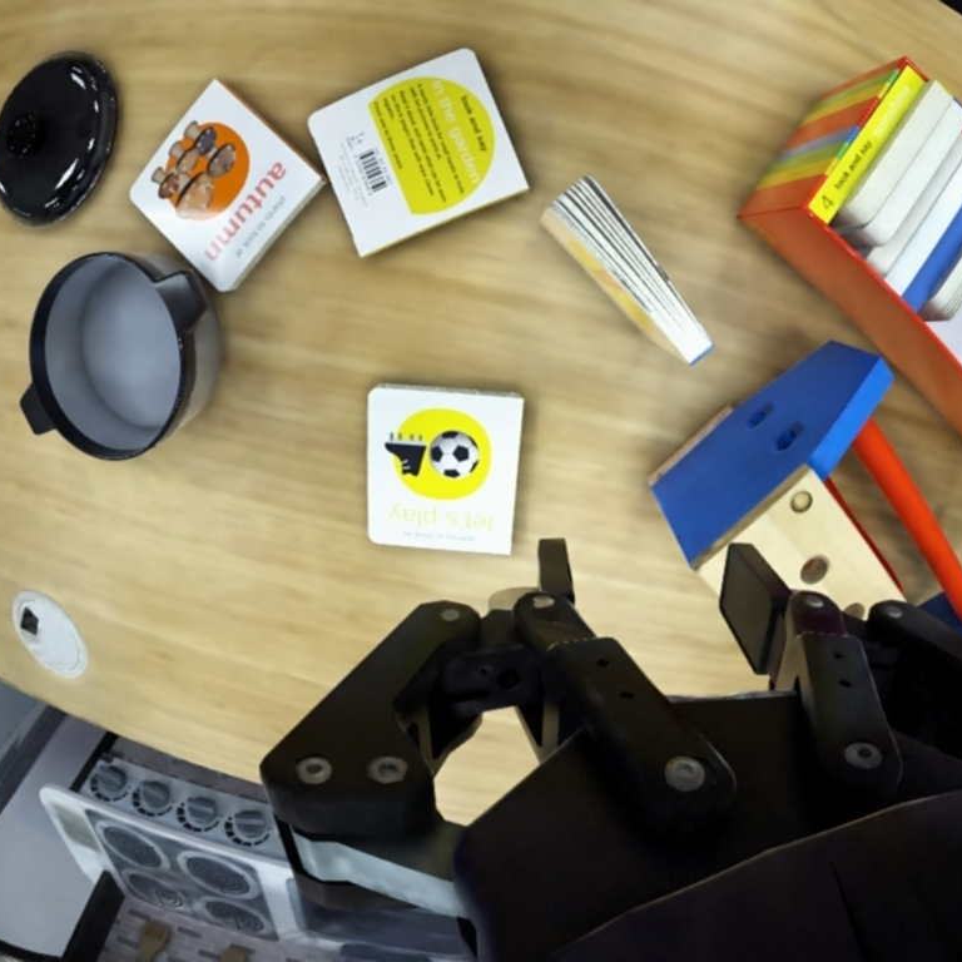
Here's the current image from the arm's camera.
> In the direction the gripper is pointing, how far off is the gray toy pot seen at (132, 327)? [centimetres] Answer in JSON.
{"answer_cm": 18.6}
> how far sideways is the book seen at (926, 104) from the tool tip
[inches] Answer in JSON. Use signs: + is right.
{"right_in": 5.9}
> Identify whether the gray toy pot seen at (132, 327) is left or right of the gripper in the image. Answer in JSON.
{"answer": "left"}
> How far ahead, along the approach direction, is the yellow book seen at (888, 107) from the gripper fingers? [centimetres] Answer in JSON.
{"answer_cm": 9.7}
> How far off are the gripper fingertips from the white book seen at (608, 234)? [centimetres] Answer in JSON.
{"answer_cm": 13.8}
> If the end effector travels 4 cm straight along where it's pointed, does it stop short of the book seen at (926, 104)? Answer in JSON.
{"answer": true}
